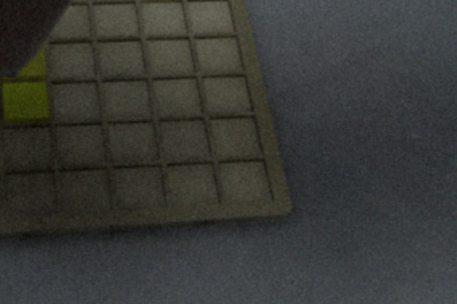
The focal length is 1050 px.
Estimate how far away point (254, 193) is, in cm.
57.9
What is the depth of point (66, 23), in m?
0.640
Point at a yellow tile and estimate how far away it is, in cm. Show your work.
Pixel: (20, 104)
Endpoints: (2, 103), (46, 100)
Span in pixels = √((46 − 2)² + (103 − 100)²) = 44 px
Actual span ≈ 2.5 cm
Distance = focal length × actual span / span in pixels = 1050 × 2.5 / 44 = 59.7 cm
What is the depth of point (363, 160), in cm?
60.3
